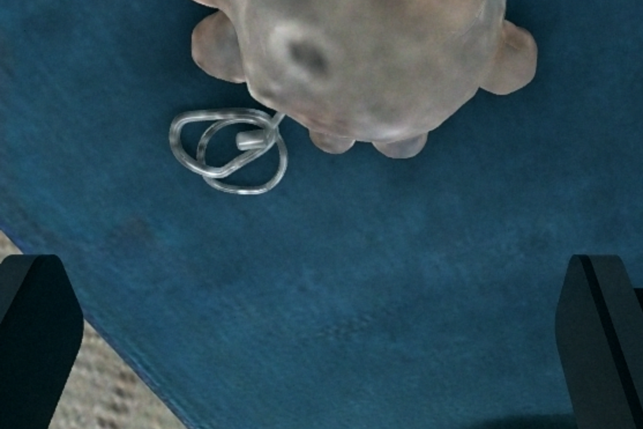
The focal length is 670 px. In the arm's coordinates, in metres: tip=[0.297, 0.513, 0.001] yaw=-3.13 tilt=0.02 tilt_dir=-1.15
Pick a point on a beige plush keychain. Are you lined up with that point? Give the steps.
Beige plush keychain: pixel (361, 28)
Going straight down, the gripper lands at: (330, 134)
Gap right in the image ~ 0.007 m
Gap up in the image ~ 0.032 m
Image right, in the arm's axes = (cos(yaw), sin(yaw)) = (cos(-3.13), sin(-3.13)) = (-1.000, -0.012)
Image up, in the arm's axes = (-sin(yaw), cos(yaw)) = (0.012, -1.000)
Move = gap right * image right + gap up * image up = 0.007 * (-1.000, -0.012) + 0.032 * (0.012, -1.000) = (-0.007, -0.032) m
New position = tip + move = (0.297, 0.513) + (-0.007, -0.032) = (0.290, 0.481) m
Length of the move = sqrt((-0.007)**2 + (-0.032)**2) = 0.033 m
Lined up (within 0.02 m)? 0.033 >= 0.02, so no
